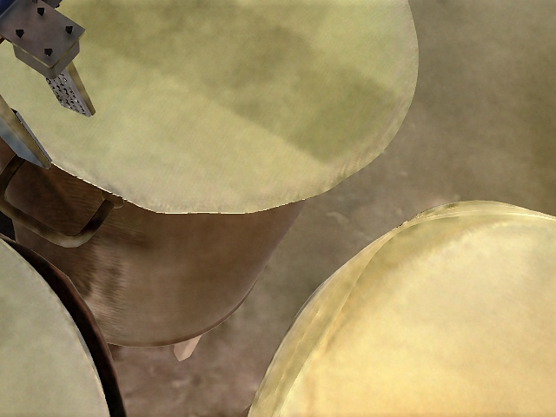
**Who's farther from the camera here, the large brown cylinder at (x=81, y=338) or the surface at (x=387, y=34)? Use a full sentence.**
In this photo, of the large brown cylinder at (x=81, y=338) and the surface at (x=387, y=34), the more distant one is the surface at (x=387, y=34).

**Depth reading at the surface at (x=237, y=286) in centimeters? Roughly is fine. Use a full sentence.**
The camera sees the surface at (x=237, y=286) at a depth of 83 cm.

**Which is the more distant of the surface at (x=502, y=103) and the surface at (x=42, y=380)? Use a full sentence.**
Between the surface at (x=502, y=103) and the surface at (x=42, y=380), the object deeper in the scene is the surface at (x=502, y=103).

